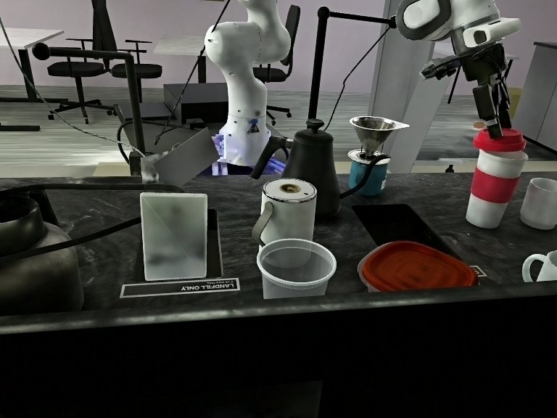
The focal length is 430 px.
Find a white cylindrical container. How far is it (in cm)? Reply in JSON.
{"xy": [278, 226], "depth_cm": 71.1}
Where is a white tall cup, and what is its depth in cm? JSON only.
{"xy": [494, 175], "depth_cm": 86.2}
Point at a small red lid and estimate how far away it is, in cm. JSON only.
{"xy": [511, 142], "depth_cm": 83.1}
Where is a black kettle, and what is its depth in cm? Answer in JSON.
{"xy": [305, 165], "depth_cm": 86.8}
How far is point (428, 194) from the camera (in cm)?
105.7
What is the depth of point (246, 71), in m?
1.150
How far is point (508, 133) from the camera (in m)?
0.858
